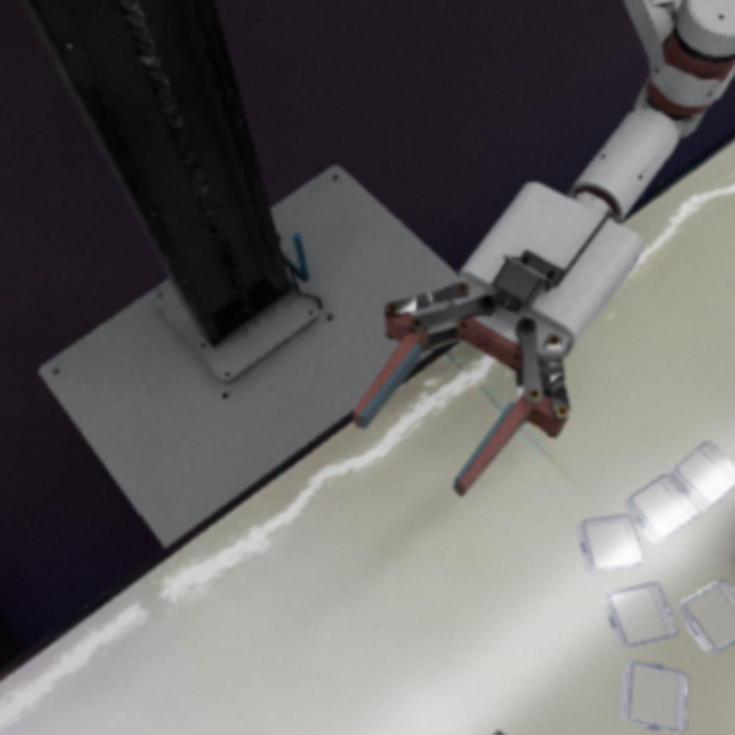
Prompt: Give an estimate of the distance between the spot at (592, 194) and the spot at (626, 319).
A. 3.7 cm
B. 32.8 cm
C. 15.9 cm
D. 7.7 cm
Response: C

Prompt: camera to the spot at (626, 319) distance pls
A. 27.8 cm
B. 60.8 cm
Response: B

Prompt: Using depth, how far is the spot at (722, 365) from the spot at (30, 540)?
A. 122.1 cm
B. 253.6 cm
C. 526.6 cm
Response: A

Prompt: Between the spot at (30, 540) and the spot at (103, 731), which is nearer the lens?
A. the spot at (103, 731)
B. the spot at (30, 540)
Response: A

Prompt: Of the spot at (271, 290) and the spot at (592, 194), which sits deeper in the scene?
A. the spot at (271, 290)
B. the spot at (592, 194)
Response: A

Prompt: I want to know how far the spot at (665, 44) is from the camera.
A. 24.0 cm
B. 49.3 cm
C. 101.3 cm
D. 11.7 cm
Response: B

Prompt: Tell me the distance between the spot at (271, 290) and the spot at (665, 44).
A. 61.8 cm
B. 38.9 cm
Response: A

